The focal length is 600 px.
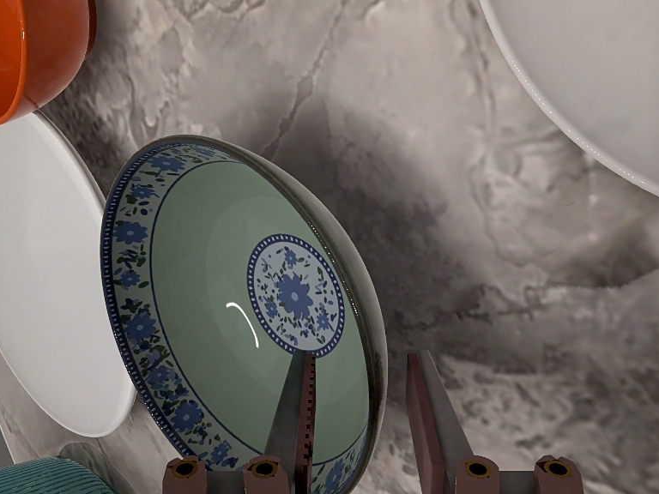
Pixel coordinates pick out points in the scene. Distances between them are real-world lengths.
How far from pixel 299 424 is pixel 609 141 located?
10.9 cm

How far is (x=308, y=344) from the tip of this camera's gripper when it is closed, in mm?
68

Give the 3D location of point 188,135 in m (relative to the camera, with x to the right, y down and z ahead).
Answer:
(-0.049, -0.038, 0.209)

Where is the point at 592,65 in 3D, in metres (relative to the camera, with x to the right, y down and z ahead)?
(0.068, -0.047, 0.154)

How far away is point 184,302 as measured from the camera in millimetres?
289

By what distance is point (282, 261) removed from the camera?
264 millimetres

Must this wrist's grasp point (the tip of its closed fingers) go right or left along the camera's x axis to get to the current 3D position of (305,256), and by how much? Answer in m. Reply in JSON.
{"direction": "left", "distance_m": 0.021}

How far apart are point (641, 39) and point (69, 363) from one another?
1.334 ft

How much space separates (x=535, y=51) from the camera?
15.6cm

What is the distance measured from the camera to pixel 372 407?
18.6 centimetres

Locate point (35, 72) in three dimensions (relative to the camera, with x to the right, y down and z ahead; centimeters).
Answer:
(-13.5, -8.0, 27.7)

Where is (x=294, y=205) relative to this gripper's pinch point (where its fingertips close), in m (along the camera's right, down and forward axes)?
(-0.021, -0.057, -0.019)

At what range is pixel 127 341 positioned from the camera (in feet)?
0.930

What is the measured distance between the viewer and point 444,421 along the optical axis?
16.3 cm

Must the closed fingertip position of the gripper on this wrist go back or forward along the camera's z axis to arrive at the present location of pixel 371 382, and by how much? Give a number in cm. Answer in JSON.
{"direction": "back", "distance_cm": 2.0}

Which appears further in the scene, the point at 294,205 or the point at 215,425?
the point at 215,425

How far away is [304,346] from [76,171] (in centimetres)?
17.4

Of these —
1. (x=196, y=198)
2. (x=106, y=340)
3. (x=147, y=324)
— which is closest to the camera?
(x=196, y=198)

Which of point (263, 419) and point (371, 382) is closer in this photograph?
point (371, 382)

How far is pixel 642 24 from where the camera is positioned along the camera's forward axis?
150 millimetres

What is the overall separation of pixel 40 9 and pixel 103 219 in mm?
98

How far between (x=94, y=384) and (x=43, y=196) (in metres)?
0.129

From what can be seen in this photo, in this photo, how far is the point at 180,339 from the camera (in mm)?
290

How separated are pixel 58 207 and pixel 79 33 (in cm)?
13.1

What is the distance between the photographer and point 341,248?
0.184 m

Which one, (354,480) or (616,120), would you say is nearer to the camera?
(616,120)

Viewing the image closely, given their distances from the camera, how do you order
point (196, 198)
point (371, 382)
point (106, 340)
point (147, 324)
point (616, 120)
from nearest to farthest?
point (616, 120) → point (371, 382) → point (196, 198) → point (147, 324) → point (106, 340)
